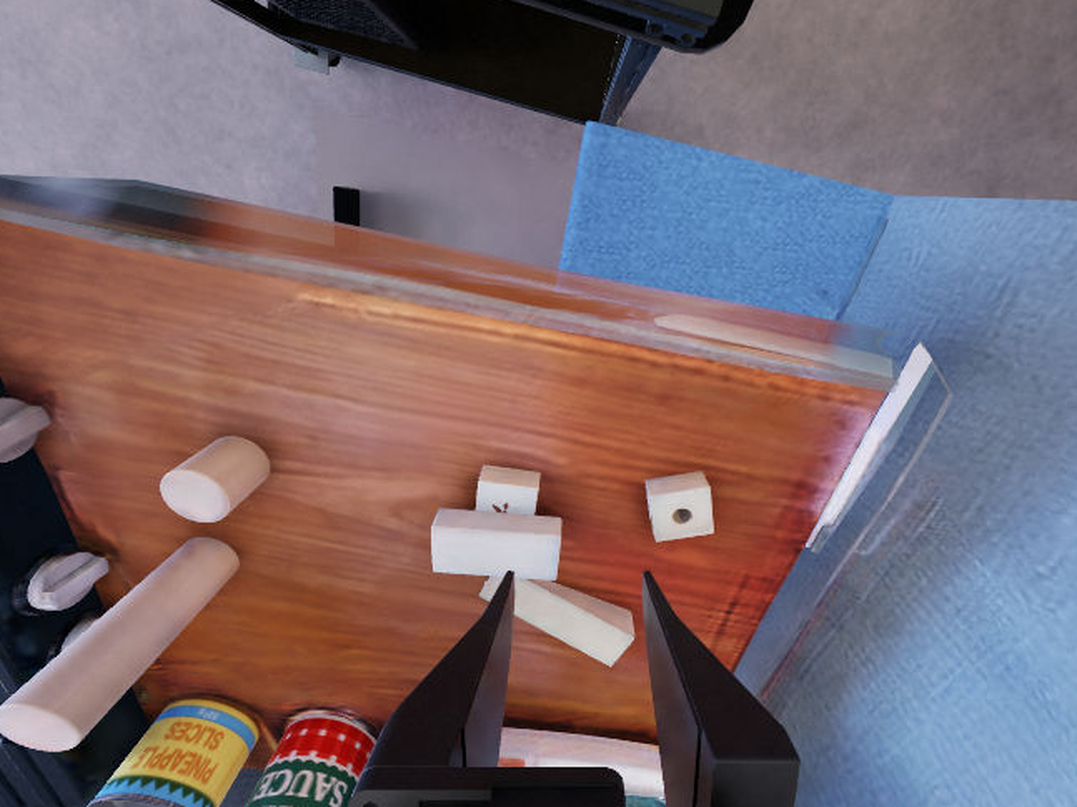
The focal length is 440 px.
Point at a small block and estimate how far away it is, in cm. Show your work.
Position in the image: (683, 504)
Edges: (675, 474), (685, 537)
Span in the image = √((685 − 675)² + (537 − 474)²) = 64 px
Actual span ≈ 3.3 cm
Distance = focal length × actual span / span in the image = 440 × 3.3 / 64 = 22.7 cm
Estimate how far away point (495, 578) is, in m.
0.259
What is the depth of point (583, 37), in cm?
56.5
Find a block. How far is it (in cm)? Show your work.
Position in the image: (516, 488)
Edges: (477, 487), (537, 495)
Span in the image = √((537 − 477)² + (495 − 487)²) = 61 px
Actual span ≈ 2.9 cm
Distance = focal length × actual span / span in the image = 440 × 2.9 / 61 = 20.9 cm
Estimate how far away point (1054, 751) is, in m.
0.257
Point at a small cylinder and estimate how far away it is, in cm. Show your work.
Position in the image: (212, 475)
Edges: (196, 454), (237, 504)
Span in the image = √((237 − 196)² + (504 − 454)²) = 65 px
Actual span ≈ 2.9 cm
Distance = focal length × actual span / span in the image = 440 × 2.9 / 65 = 19.6 cm
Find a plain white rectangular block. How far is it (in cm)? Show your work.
Position in the image: (521, 546)
Edges: (431, 539), (559, 549)
Span in the image = √((559 − 431)² + (549 − 539)²) = 128 px
Actual span ≈ 6.1 cm
Distance = focal length × actual span / span in the image = 440 × 6.1 / 128 = 21.0 cm
